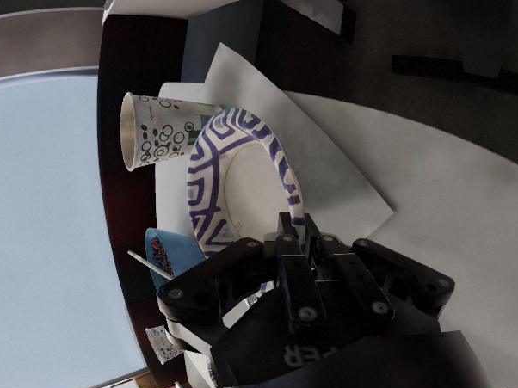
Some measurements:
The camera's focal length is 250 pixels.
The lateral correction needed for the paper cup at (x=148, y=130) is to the left.
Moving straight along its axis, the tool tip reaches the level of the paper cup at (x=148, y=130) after 8 centimetres.
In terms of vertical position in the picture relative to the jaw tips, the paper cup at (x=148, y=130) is further up.
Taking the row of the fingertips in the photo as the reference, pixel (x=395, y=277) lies below it.
